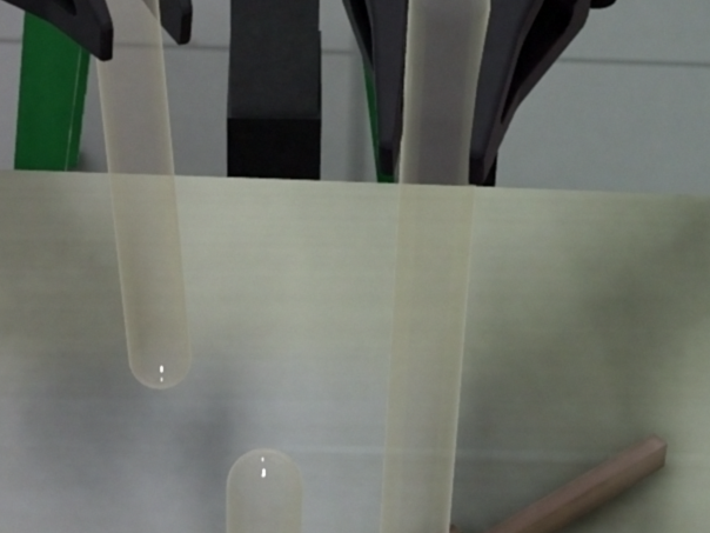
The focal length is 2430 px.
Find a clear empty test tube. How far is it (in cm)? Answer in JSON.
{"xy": [417, 441], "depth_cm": 64.6}
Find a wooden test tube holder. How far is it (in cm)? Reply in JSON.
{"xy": [620, 470], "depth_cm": 89.4}
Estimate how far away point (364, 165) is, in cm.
222.0
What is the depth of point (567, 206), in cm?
103.0
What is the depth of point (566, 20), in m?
0.615
